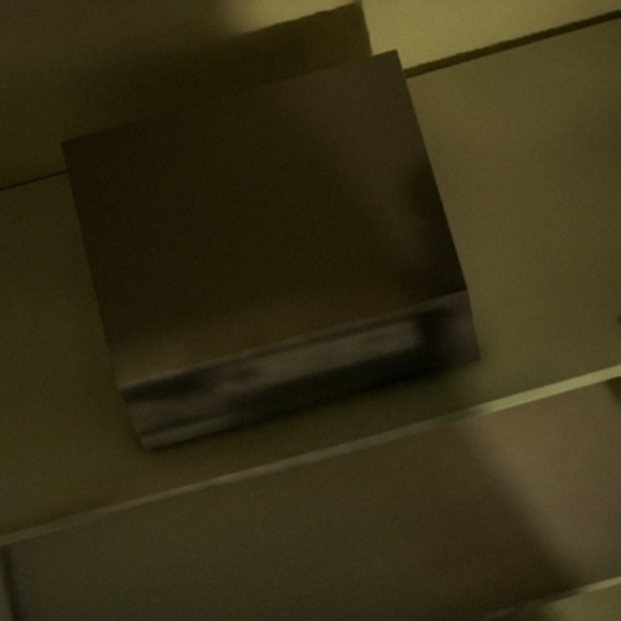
Report the depth value at the box. In cm, please. Number only.

221

the box how wide
In cm, please. Number only.

26

